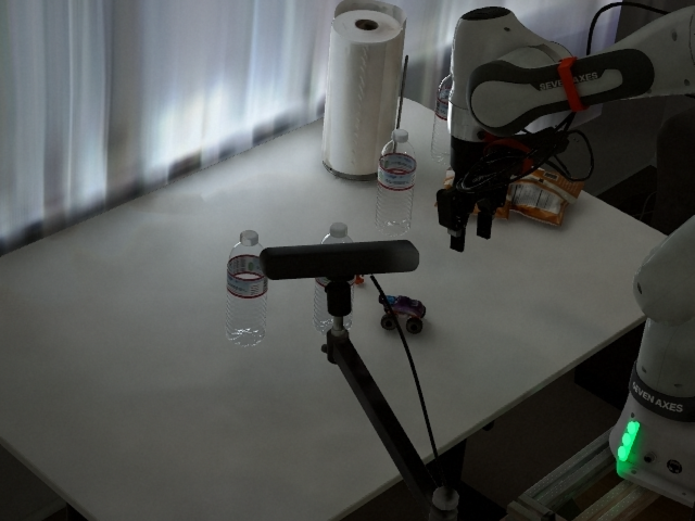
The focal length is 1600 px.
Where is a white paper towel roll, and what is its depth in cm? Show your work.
Position in the image: (359, 101)
Opposite edges: (326, 83), (398, 91)
Span in pixels = sqrt((398 - 326)^2 + (91 - 83)^2) = 72 px
True span: about 13.8 cm
Distance = focal length * true span / span in pixels = 1600 * 13.8 / 72 = 306.7 cm
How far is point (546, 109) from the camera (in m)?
2.052
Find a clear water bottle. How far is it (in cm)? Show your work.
Position in the image: (390, 189)
Opposite edges: (378, 186), (413, 190)
Span in pixels = sqrt((413 - 378)^2 + (190 - 186)^2) = 35 px
True span: about 6.1 cm
Distance = focal length * true span / span in pixels = 1600 * 6.1 / 35 = 278.9 cm
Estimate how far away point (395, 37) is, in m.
2.785
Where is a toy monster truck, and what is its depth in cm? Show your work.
Position in the image: (411, 307)
Opposite edges: (398, 316), (419, 300)
Span in pixels = sqrt((419 - 398)^2 + (316 - 300)^2) = 26 px
True span: about 4.3 cm
Distance = focal length * true span / span in pixels = 1600 * 4.3 / 26 = 264.6 cm
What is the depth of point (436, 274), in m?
2.707
